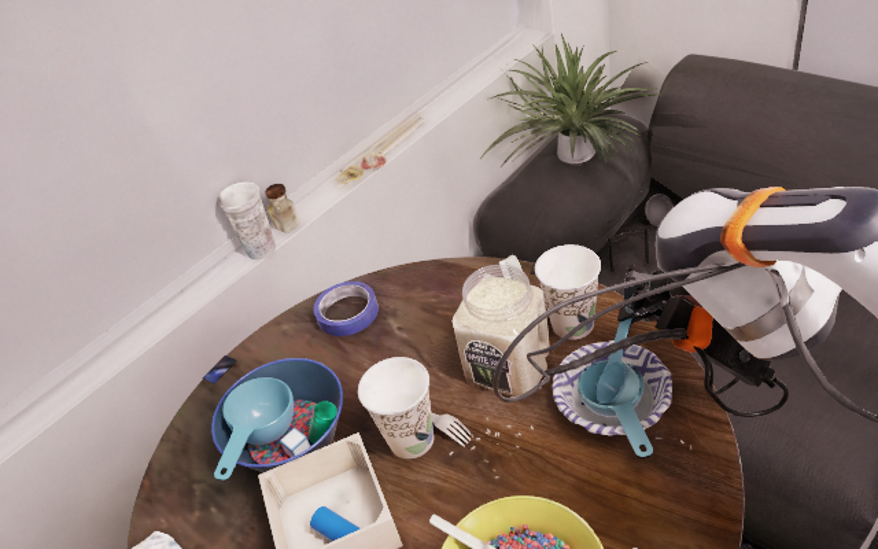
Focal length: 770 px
Input: Give your best guess for how wide the paper cup at (412, 433) is. (in centimeters)
Output: about 8.0 cm
Input: How much does the paper cup at (412, 433) measure along its longest side in centimeters?
Output: about 12.9 cm
Input: Compute the depth of the yellow bowl at (542, 511) in camera coordinates. (in centimeters)
Output: about 84.1 cm
